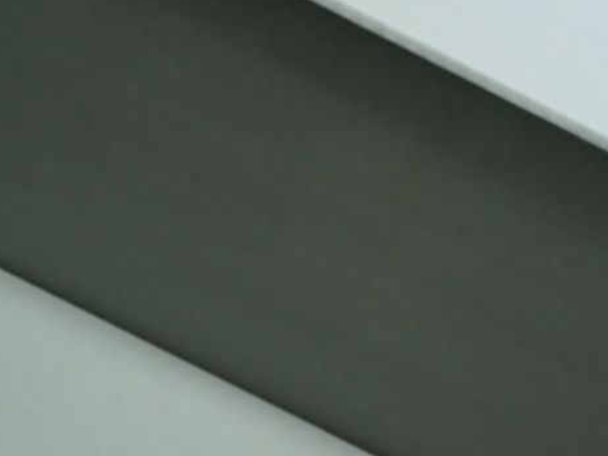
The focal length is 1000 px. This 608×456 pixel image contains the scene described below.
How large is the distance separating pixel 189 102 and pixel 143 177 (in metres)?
0.020

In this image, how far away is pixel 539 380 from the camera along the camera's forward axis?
0.137 metres

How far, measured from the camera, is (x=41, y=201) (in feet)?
0.508

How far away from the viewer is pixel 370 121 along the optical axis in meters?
0.112

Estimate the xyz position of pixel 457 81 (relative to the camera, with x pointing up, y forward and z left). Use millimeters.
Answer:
(15, 102, -16)

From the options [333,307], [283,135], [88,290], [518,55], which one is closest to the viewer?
[518,55]

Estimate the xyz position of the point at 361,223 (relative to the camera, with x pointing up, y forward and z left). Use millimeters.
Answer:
(1, 127, -7)

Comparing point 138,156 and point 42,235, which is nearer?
point 138,156

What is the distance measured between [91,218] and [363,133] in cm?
5.6

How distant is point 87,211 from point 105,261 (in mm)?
12

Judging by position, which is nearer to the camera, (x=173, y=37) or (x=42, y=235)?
(x=173, y=37)

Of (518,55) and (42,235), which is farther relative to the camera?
(42,235)

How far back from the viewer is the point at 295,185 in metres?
0.126

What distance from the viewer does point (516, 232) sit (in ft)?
0.379

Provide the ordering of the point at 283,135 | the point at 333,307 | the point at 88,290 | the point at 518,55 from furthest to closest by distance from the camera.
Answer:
the point at 88,290, the point at 333,307, the point at 283,135, the point at 518,55

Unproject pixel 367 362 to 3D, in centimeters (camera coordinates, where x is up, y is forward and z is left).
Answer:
(-2.0, 15.2, -1.0)

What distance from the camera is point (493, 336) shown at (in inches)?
5.25

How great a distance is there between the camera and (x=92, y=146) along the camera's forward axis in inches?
5.43

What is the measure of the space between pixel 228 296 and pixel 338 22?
62 mm

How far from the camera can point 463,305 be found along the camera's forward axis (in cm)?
13.1

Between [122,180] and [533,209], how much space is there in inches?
2.34

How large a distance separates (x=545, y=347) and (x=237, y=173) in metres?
0.046

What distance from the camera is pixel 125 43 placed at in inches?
4.68
